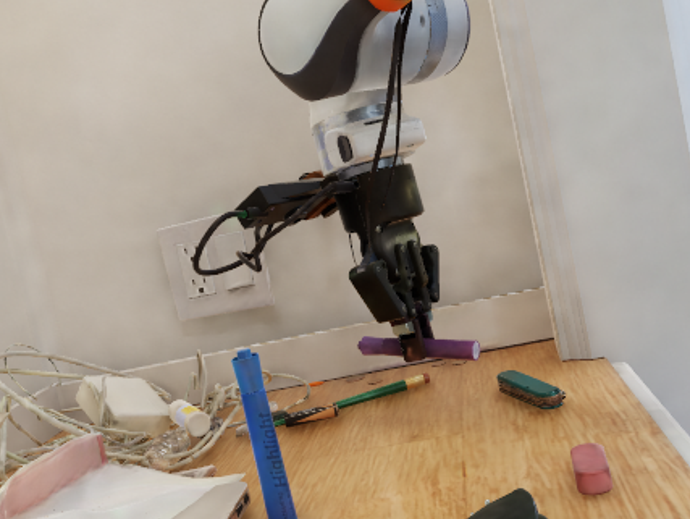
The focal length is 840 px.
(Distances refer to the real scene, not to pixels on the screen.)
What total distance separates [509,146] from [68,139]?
0.494 m

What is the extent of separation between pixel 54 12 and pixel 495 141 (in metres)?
0.510

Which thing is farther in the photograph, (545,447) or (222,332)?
(222,332)

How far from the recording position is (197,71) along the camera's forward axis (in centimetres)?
92.7

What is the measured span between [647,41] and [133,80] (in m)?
0.541

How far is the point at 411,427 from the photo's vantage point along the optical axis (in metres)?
0.704

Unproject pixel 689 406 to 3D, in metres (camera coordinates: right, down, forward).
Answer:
(0.321, 0.137, 0.782)

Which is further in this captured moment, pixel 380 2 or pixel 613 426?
pixel 613 426

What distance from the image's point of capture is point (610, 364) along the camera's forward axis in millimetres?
761

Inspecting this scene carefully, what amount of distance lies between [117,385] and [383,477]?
34.7cm

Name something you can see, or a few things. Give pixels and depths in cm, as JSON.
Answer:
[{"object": "purple marker", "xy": [456, 350], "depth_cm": 74.6}, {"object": "green pencil", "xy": [361, 396], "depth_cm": 81.2}, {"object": "blue marker", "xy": [272, 477], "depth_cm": 54.5}, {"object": "tangled white cables", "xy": [0, 455], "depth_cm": 65.6}]

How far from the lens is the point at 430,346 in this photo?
0.760 meters

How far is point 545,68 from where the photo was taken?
2.495 ft

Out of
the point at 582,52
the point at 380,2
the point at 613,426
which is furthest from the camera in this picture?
the point at 582,52

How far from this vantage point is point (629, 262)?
2.534 ft

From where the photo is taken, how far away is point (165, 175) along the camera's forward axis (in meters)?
0.946

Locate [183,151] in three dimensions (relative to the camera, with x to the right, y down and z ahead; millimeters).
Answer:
(-180, -121, 940)

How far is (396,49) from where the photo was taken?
0.595 m
